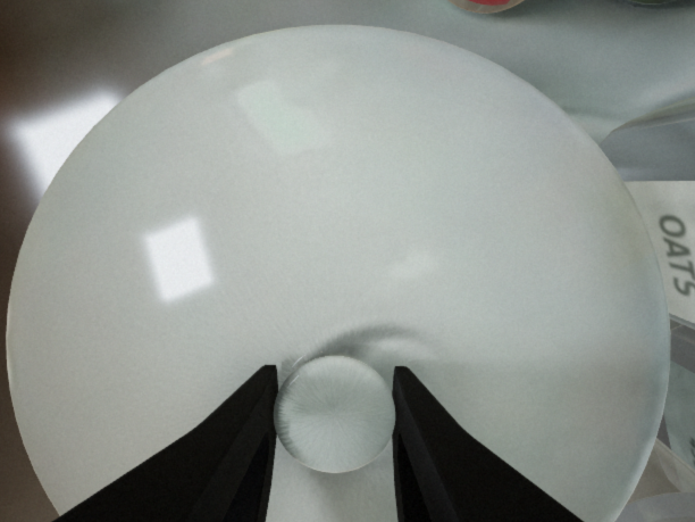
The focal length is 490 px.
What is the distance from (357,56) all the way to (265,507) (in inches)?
3.96

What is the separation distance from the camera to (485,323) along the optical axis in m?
0.116

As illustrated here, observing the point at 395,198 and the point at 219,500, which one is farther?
the point at 395,198

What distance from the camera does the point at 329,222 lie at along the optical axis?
11.3 cm

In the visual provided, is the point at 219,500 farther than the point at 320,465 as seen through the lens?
No

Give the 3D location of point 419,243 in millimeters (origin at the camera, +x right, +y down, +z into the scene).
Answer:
(17, -4, 113)

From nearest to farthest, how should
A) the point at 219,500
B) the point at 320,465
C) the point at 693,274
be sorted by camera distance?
the point at 219,500, the point at 320,465, the point at 693,274

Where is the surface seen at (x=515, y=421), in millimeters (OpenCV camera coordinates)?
(41, 39, 120)

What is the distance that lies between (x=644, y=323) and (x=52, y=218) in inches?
5.89

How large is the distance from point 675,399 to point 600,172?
154 millimetres

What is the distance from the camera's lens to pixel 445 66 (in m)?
0.115

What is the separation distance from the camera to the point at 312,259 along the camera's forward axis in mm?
113

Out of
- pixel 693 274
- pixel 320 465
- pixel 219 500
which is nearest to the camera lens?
pixel 219 500

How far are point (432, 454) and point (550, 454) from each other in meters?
0.070

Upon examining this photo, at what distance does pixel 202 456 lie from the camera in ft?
0.223

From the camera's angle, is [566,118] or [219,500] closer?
[219,500]

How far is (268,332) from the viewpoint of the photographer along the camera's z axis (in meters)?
0.115

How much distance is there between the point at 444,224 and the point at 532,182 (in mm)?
23

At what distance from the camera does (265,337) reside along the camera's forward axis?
0.115 metres

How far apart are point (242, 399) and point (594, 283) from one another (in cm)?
8.7

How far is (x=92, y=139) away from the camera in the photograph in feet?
0.389

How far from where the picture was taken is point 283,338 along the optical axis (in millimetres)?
115

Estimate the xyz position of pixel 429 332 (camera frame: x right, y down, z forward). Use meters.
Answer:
(0.019, 0.017, 0.115)
